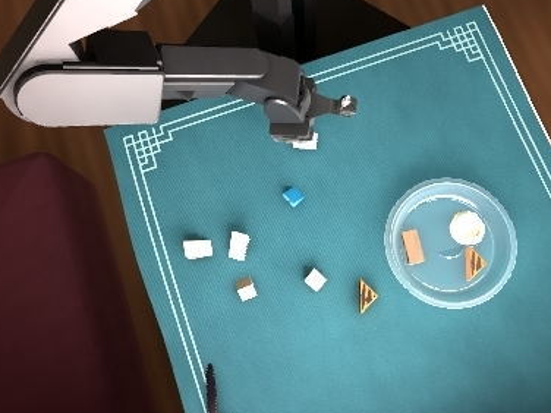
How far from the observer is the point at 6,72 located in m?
0.646

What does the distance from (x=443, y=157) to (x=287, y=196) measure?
1.003 feet

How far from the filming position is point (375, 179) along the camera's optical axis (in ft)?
3.411

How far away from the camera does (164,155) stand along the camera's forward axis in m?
1.077

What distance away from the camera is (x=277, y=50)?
1.349 m

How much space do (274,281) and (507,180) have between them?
1.551ft

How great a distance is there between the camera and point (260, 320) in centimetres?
99.5

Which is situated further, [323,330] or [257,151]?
[257,151]

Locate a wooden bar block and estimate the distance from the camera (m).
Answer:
(413, 252), 0.985 m

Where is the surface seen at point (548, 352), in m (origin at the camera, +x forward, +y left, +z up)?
(0.949, -0.472, -0.252)

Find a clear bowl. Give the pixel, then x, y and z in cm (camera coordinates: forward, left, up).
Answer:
(449,268), at (98.8, -31.1, -11.2)

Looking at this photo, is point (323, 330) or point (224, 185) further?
point (224, 185)

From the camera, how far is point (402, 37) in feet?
3.617

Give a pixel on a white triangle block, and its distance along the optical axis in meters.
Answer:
(205, 249), 1.021 meters

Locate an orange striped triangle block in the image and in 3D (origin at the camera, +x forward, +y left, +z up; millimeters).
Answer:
(475,265), at (959, -348, -103)

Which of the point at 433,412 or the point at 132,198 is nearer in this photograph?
the point at 433,412

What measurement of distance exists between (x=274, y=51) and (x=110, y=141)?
0.491 meters

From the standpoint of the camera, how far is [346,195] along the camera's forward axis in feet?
3.400

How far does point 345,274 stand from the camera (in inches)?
39.51

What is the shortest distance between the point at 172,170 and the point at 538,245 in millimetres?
691

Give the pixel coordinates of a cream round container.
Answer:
(474, 232)

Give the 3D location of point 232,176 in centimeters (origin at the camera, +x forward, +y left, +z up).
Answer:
(105.9, 8.1, 5.7)
